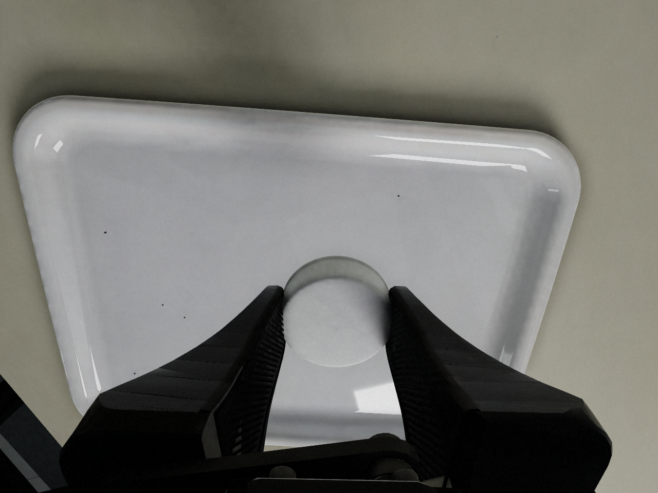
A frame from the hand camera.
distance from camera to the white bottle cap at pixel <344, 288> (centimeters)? roughly 11.1 centimetres
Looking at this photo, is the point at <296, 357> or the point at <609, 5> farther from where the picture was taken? the point at <296, 357>
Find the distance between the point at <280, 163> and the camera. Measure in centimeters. roughly 16.4 centimetres
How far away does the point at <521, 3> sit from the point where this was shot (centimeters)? roughly 14.4 centimetres
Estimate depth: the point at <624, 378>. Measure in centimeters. roughly 21.3 centimetres
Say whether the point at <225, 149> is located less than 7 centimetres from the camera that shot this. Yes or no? no
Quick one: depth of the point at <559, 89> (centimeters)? roughly 15.6 centimetres
